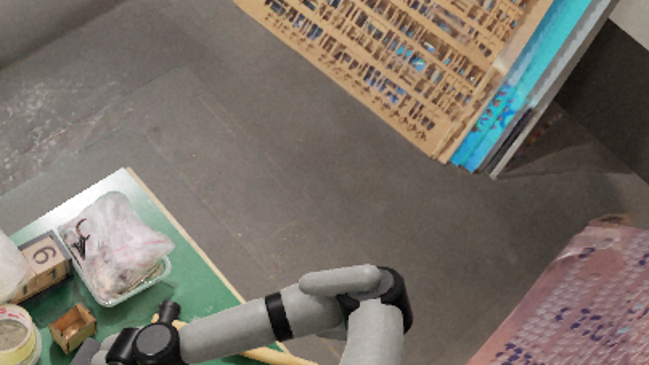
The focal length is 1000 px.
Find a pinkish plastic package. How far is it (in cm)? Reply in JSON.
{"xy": [130, 261], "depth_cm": 164.4}
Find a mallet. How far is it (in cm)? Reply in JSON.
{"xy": [293, 364], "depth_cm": 164.0}
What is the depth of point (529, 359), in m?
2.526
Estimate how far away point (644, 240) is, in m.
2.769
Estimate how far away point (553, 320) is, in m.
2.620
